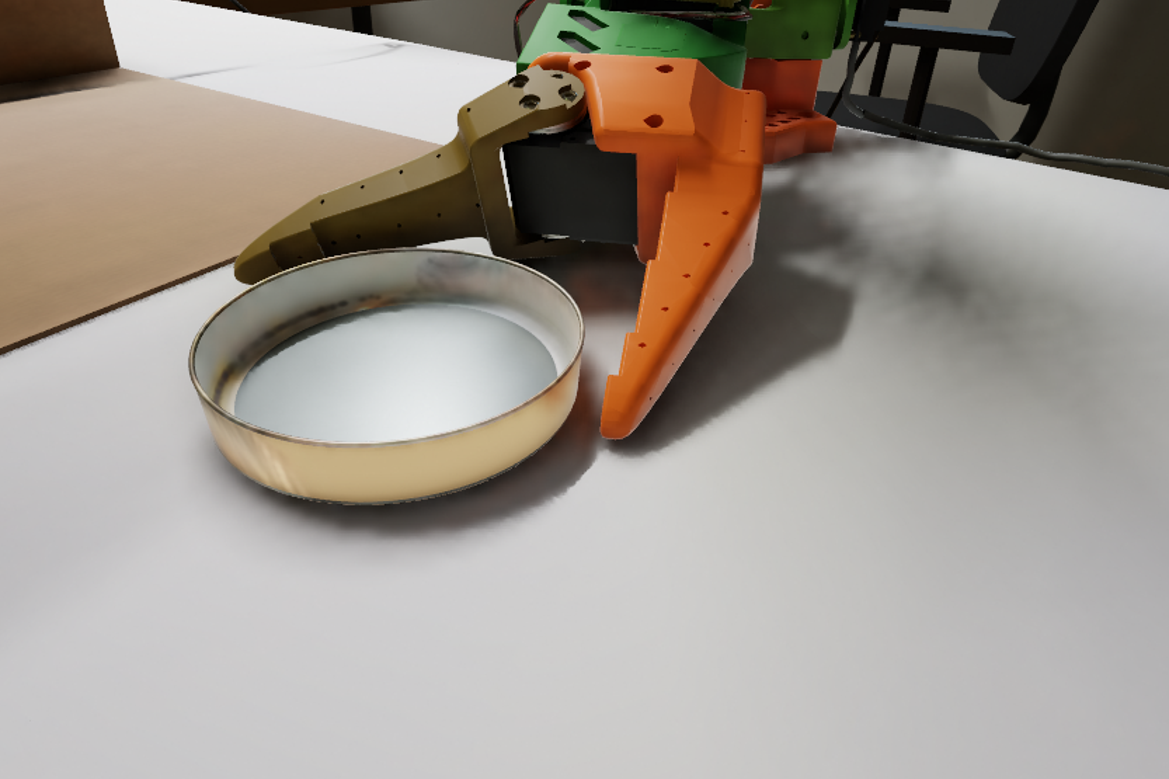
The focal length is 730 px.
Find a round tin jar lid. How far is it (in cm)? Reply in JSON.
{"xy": [378, 354], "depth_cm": 16.1}
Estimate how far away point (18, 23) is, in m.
0.332
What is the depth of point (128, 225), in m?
0.209
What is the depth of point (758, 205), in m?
0.168
